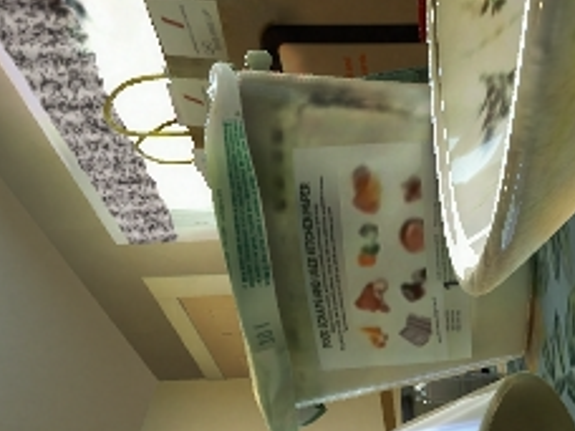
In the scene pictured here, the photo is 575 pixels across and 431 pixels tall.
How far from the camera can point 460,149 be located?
0.28 m

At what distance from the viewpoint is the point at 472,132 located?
0.920ft

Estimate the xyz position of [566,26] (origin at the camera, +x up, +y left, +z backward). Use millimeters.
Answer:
(24, -36, -60)

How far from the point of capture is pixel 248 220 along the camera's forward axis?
0.32m

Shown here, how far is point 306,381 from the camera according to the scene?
1.236ft

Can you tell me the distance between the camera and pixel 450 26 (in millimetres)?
320

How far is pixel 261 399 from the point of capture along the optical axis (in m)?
0.35

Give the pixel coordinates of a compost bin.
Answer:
(336, 265)

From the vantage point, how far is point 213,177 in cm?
32.9

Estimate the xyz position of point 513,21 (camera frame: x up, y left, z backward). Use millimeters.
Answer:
(112, -134, -276)

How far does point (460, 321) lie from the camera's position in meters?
0.33
